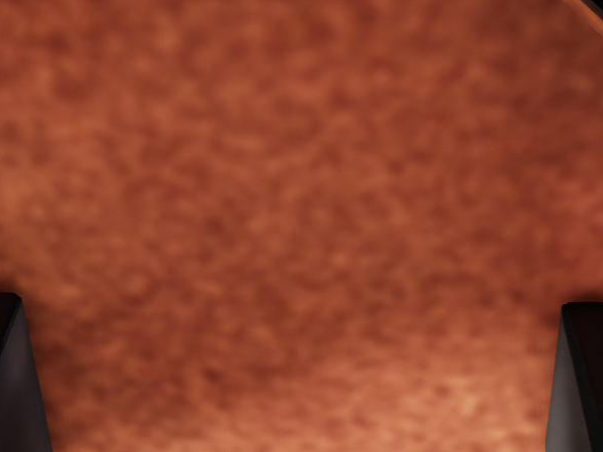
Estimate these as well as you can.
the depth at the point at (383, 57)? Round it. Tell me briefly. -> From the lens, the point at (383, 57) is about 0.11 meters away.
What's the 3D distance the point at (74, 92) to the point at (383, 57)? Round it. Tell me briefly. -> The point at (74, 92) and the point at (383, 57) sit about 0.03 meters from each other.
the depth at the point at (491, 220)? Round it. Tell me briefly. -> The point at (491, 220) lies at roughly 0.11 meters from the camera.
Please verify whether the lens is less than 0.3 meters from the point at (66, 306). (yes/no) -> yes
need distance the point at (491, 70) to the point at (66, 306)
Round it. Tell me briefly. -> Measured in 3D, the distance from the point at (491, 70) to the point at (66, 306) is 0.05 meters.
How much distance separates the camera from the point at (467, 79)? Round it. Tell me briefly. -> The estimated depth of the point at (467, 79) from the camera is 0.11 meters.
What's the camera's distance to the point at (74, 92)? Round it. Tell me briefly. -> The depth of the point at (74, 92) is 0.11 meters.
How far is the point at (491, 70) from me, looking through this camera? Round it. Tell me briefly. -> From the lens, the point at (491, 70) is about 0.11 meters away.
